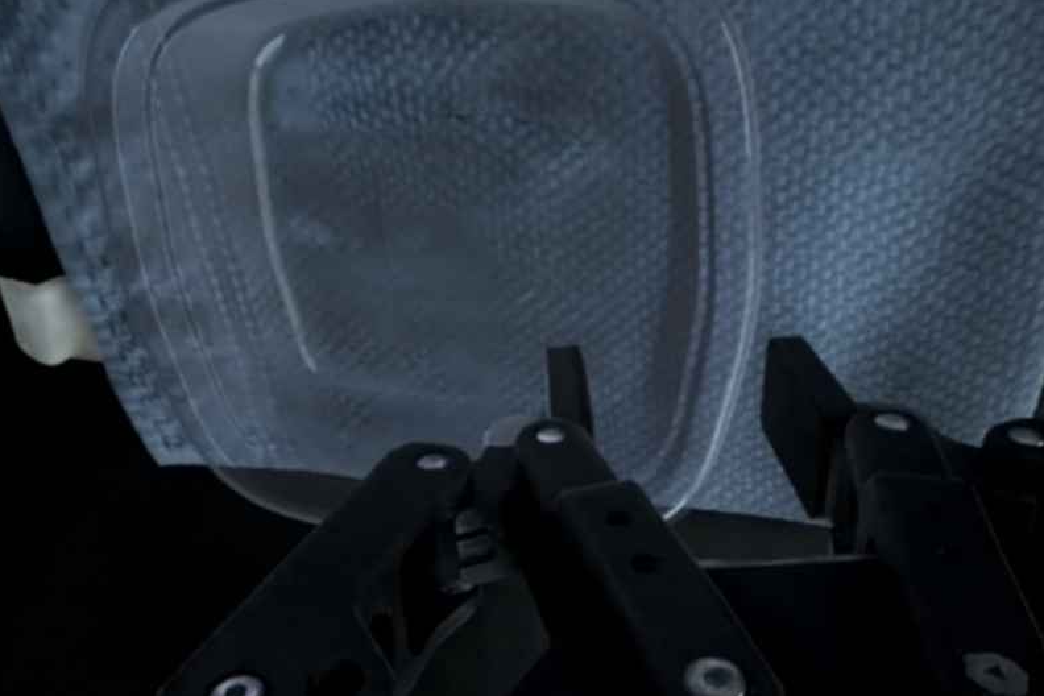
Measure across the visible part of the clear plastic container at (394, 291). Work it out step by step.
True size ≈ 17.1 cm
Edges: (96, 202), (776, 202)
Apparent size = 776 − 96 = 680 px
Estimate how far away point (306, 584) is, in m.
0.10
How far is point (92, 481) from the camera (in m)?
0.37
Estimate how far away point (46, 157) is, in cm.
27.0
